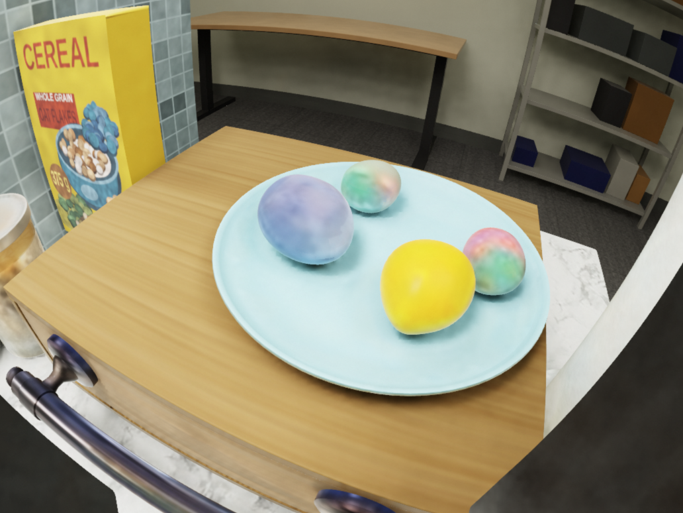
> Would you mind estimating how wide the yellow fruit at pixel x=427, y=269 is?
5.7 cm.
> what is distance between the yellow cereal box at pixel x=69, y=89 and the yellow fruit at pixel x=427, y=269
38.6 cm.
